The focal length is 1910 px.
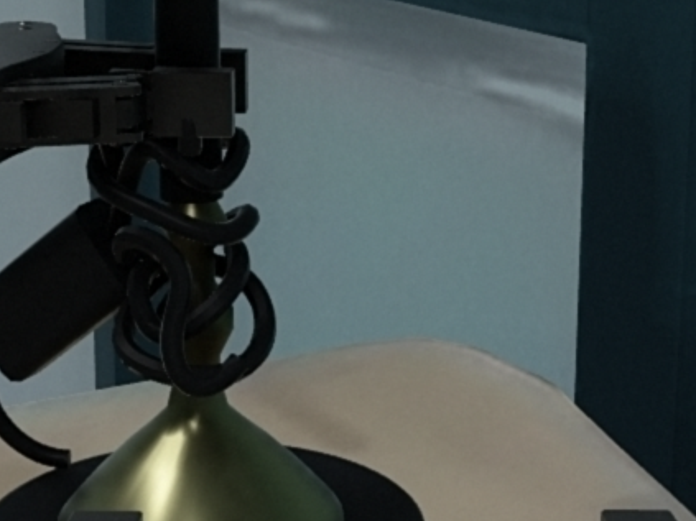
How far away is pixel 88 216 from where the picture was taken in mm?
548

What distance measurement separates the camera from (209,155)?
20.80 inches

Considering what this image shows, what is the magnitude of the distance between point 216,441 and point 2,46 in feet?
0.413

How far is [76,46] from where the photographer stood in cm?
55.5

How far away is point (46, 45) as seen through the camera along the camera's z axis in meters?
0.530

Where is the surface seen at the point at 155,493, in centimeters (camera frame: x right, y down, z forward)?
(-5.4, 6.5, 53.7)

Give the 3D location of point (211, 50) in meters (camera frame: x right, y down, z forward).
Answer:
(-0.037, -0.057, 0.521)

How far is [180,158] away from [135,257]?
0.153ft

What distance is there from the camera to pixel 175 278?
522 millimetres

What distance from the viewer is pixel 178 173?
52.0 centimetres

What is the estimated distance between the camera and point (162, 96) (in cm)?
51.1

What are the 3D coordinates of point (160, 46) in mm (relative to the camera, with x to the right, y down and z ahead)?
(-51, -58, 521)

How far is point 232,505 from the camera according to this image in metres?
0.536

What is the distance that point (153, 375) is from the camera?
1.725 ft
